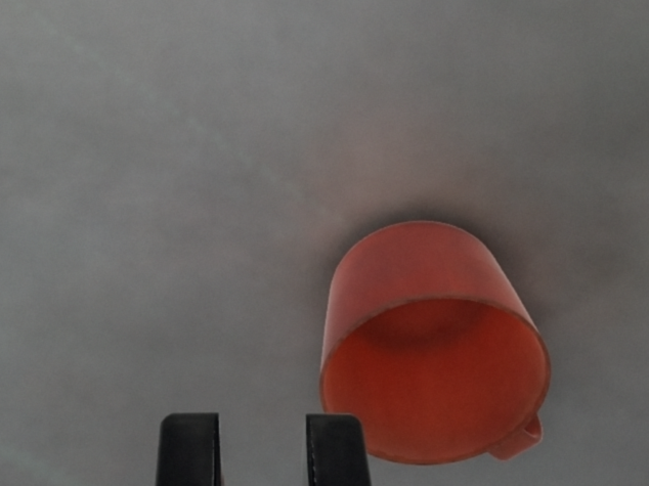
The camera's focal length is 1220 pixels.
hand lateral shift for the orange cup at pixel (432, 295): Right: 45 mm
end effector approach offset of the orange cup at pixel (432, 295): 124 mm
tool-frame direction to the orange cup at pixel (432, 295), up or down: Down
